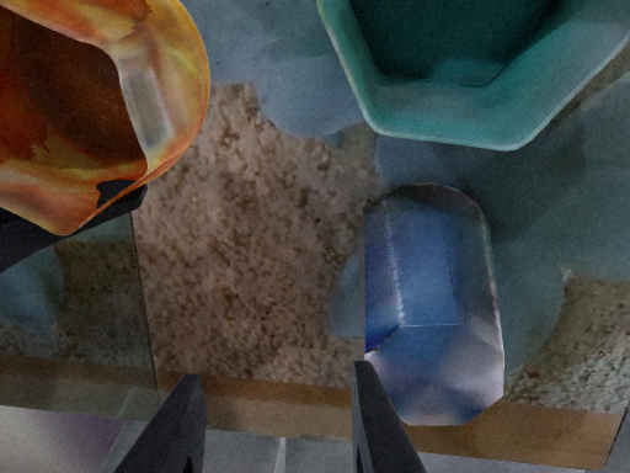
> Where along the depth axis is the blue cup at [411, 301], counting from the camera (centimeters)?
24.7
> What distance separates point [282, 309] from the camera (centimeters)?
38.5
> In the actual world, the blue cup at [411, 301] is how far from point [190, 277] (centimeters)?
18.2
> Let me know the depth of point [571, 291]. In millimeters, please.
353
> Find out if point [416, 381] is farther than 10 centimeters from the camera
yes
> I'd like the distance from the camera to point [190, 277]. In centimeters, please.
38.1
